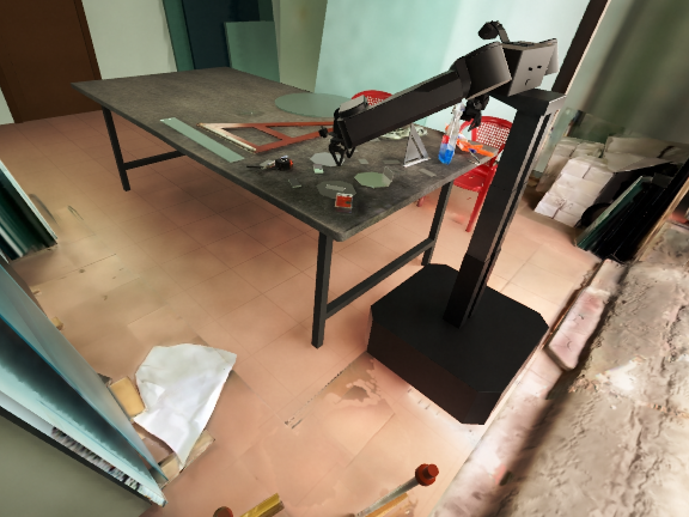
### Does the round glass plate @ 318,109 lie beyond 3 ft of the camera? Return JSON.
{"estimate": true}

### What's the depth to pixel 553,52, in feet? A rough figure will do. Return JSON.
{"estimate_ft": 4}

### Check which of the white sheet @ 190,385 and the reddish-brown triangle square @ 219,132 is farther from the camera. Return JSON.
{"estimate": "reddish-brown triangle square"}

